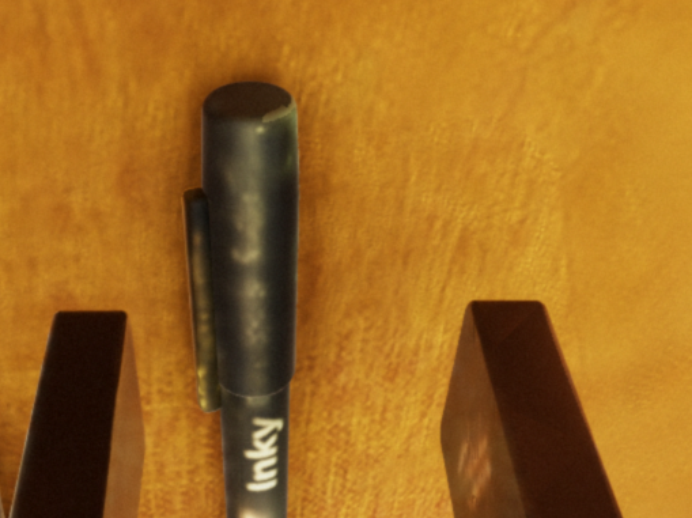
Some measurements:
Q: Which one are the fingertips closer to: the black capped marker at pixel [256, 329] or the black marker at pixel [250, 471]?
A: black capped marker
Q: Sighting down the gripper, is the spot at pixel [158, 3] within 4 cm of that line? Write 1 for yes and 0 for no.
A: 1
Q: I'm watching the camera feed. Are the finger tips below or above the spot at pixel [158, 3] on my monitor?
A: below
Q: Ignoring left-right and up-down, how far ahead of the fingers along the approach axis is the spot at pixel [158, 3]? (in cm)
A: 5.7
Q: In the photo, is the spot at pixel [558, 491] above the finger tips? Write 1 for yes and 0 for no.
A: 0
